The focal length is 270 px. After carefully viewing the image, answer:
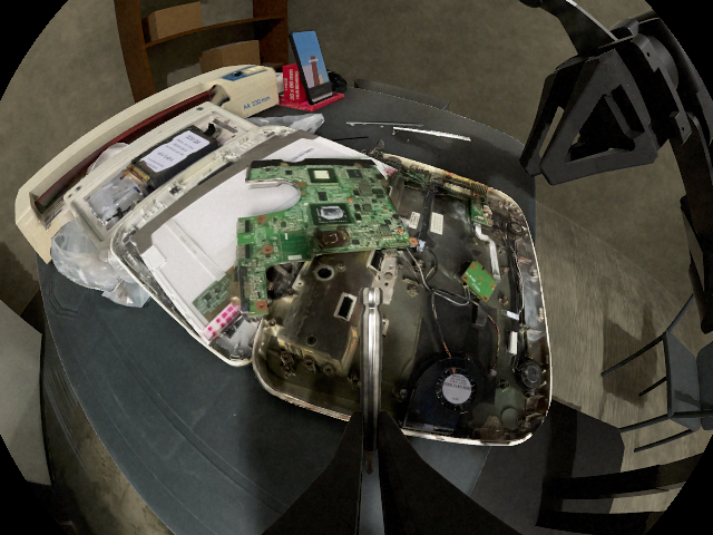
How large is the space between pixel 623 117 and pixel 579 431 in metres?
0.899

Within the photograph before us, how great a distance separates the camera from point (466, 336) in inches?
7.56

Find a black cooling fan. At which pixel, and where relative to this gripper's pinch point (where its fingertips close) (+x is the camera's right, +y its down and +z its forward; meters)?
(433, 406), offset (0.043, 0.029, 0.059)

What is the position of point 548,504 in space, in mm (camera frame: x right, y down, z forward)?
(518, 638, 393)

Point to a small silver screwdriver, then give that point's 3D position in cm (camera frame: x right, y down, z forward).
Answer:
(372,411), at (0.6, 5.0, 8.4)

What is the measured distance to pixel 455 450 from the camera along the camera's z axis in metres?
0.142

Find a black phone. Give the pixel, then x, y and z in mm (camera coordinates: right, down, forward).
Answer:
[305, 56], at (-99, -412, 410)

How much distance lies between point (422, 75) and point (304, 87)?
146.8 cm

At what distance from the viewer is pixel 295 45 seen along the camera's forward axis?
381 mm

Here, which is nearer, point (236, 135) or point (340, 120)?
point (236, 135)

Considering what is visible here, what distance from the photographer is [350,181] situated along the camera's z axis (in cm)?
24.7

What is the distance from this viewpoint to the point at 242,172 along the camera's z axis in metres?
0.253

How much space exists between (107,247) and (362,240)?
0.253 meters

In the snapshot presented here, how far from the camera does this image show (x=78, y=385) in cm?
13.2

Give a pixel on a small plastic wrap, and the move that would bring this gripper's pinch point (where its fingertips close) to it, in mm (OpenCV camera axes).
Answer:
(103, 202), offset (-292, -131, 116)

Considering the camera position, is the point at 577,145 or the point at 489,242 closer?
the point at 577,145

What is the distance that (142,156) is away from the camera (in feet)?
0.789

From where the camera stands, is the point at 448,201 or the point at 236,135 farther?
the point at 236,135

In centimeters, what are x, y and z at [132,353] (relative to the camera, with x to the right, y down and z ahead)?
(-18.6, 7.2, 16.2)

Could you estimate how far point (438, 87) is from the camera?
4.795 ft

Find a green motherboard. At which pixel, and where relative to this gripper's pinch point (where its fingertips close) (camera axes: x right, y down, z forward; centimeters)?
[345,207], offset (-1.4, -10.6, 13.1)

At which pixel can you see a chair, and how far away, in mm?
[619, 363], 743 mm

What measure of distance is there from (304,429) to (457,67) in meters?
1.899
